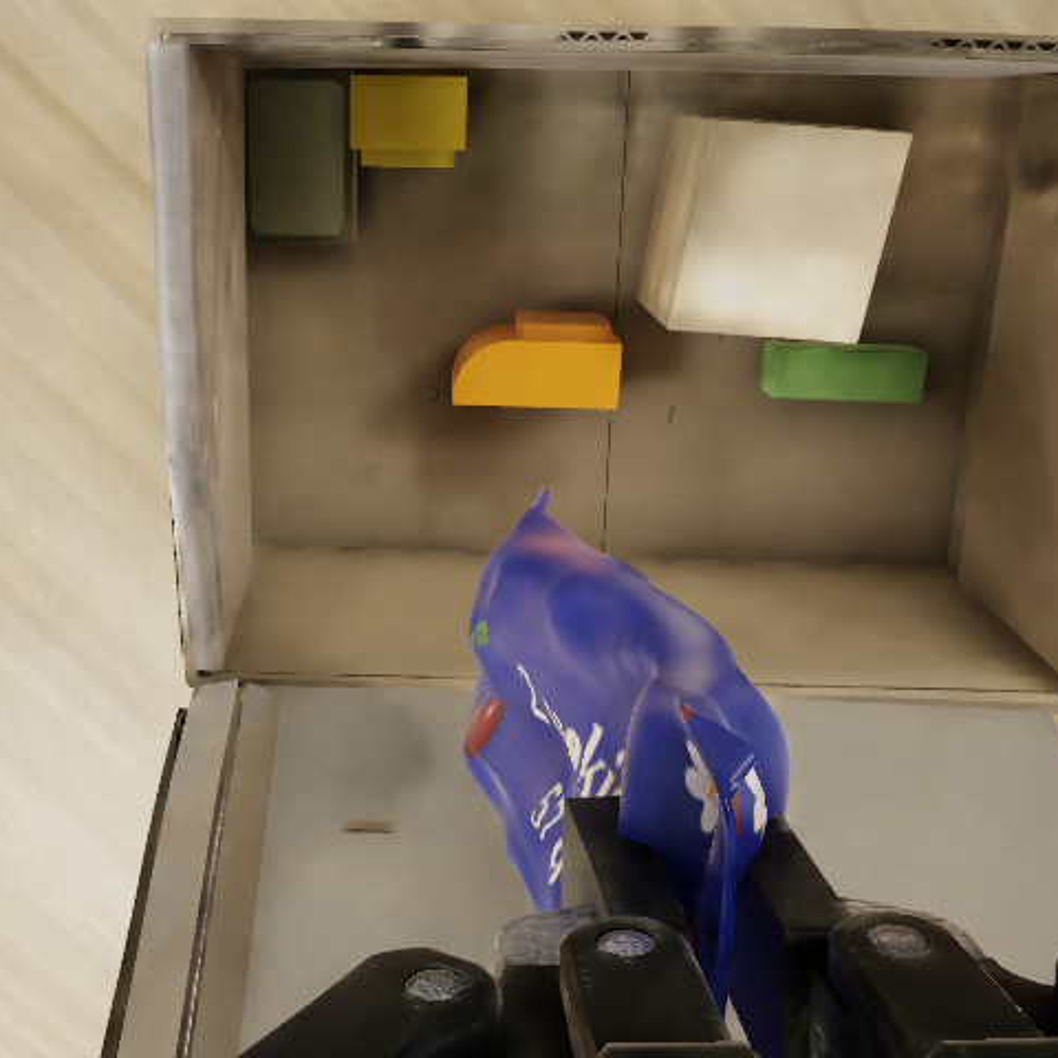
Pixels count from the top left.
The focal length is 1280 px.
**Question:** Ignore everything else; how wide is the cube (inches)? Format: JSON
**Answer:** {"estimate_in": 2.7}

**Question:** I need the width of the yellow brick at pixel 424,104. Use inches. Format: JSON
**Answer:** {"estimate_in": 1.2}

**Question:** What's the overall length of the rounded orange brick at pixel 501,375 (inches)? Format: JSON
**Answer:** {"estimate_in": 2.0}

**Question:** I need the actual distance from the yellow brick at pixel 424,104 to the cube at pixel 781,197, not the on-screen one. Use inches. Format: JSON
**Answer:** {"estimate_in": 3.9}

